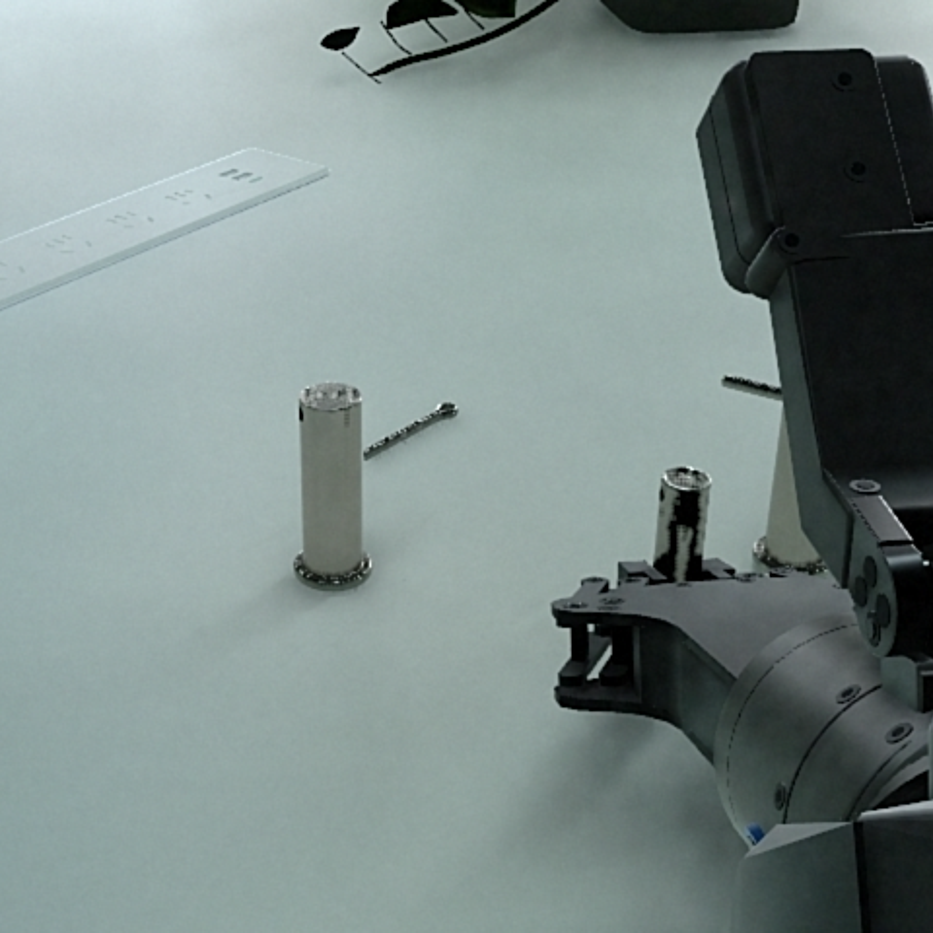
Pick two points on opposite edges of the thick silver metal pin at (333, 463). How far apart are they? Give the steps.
True size: about 6.7 cm
Edges: (333, 383), (333, 590)
Apparent size = 590 - 383 = 207 px
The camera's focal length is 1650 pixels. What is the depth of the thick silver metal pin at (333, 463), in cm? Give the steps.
Distance = focal length * true size / apparent size = 1650 * 6.7 / 207 = 53.4 cm
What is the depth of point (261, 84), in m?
1.041
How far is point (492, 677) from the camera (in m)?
0.490
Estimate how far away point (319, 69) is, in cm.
107.1
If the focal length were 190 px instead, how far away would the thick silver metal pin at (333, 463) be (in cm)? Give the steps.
Distance = focal length * true size / apparent size = 190 * 6.7 / 207 = 6.1 cm
